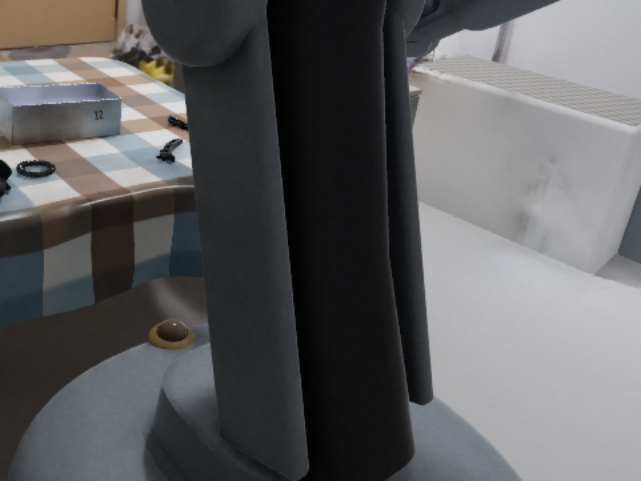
Which is the far one, the open rectangular box at x=31, y=109 or point x=284, y=289? Tell me briefly.
Farther: the open rectangular box at x=31, y=109
Which is the far one, point x=315, y=264 or point x=141, y=379? Tell me briefly.
Farther: point x=141, y=379
Which is the far one, point x=380, y=232 or point x=495, y=456? Tell me briefly.
Farther: point x=495, y=456
Which is the far one, point x=347, y=185 or point x=60, y=72? Tell me briefly.
Farther: point x=60, y=72
Please estimate how far the open rectangular box at x=31, y=109 lies from point x=60, y=72. Tell me briefly.
That's roughly 43 cm.
